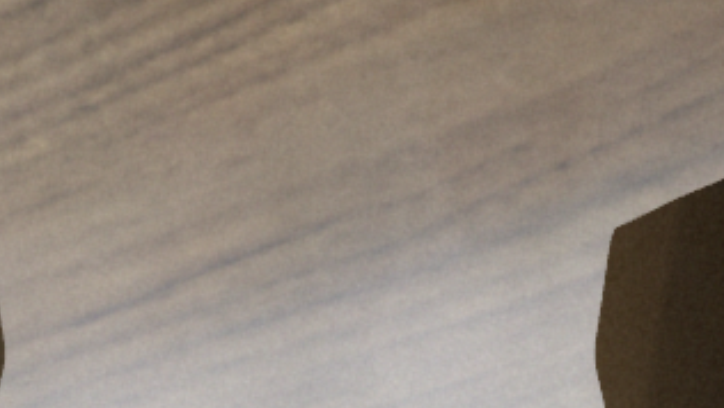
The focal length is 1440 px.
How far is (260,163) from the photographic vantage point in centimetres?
26.1

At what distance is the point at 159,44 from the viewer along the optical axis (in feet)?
0.859

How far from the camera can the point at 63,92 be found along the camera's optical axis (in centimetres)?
26.2

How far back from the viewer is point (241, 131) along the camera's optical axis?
261 millimetres

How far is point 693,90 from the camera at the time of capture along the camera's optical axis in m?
0.259

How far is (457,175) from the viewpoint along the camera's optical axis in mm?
260

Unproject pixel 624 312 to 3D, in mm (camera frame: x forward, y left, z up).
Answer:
(93, -17, -7)

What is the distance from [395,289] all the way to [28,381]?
69 millimetres

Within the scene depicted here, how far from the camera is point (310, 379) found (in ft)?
0.854

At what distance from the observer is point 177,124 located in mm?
262

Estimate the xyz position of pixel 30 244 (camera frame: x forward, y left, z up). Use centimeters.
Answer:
(26.2, 6.0, -0.7)

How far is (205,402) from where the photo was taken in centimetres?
26.1

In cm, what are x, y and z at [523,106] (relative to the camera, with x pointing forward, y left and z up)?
(26.0, -2.9, 1.7)

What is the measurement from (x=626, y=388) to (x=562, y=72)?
0.564 ft

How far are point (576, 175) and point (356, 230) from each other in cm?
4.0
